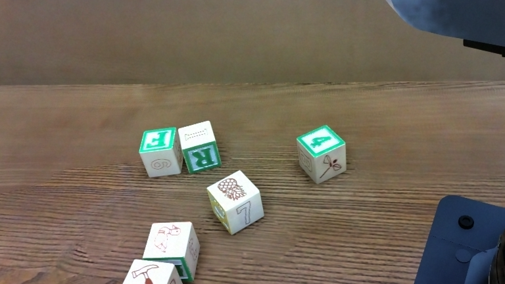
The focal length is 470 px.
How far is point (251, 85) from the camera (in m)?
0.514
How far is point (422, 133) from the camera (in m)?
0.415
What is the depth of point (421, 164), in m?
0.387
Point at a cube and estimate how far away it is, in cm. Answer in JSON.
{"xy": [313, 155], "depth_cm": 36.9}
